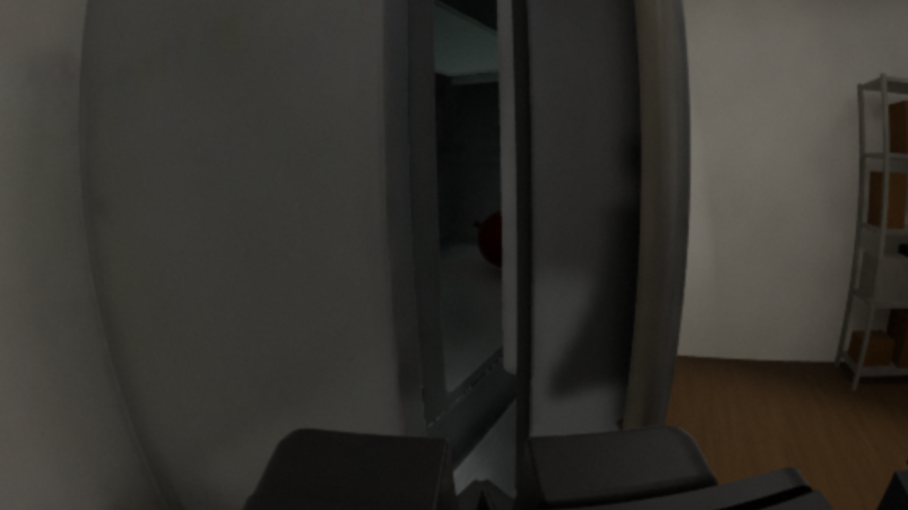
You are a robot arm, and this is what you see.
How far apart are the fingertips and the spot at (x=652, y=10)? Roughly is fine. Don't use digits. Seventeen centimetres
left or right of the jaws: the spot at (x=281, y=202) Left
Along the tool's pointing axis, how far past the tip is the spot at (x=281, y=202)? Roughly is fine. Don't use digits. Ten centimetres
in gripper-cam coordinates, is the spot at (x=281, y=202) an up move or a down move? Up
